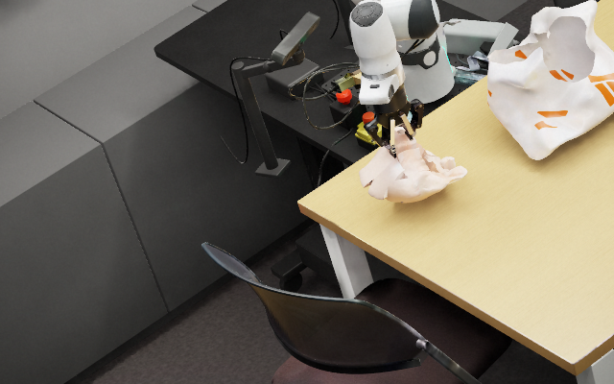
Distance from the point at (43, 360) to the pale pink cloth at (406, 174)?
Just about 1.81 meters.
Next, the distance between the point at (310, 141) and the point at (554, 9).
About 0.78 meters, straight-line.
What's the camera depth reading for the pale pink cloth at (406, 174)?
I'd estimate 3.94 meters.
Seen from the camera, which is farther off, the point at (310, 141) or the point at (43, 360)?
The point at (43, 360) is the farther one.
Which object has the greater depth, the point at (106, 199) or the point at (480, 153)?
The point at (106, 199) is the more distant one.
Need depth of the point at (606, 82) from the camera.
Around 4.07 meters.
